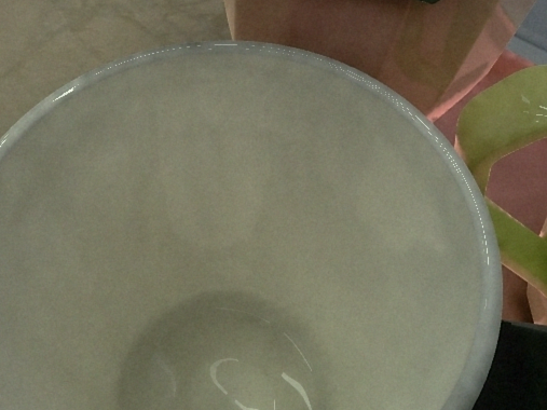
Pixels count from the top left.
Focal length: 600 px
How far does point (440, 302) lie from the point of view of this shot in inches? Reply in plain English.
It's roughly 4 inches from the lens.
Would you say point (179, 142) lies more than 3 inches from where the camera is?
yep
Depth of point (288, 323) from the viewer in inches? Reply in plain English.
Depth: 7 inches.
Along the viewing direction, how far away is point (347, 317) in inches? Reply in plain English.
Close to 6 inches.
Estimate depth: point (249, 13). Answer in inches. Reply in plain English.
6 inches or so.
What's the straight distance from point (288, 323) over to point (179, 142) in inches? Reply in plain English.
Around 3 inches.
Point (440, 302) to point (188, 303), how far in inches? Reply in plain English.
Somewhere around 4 inches.
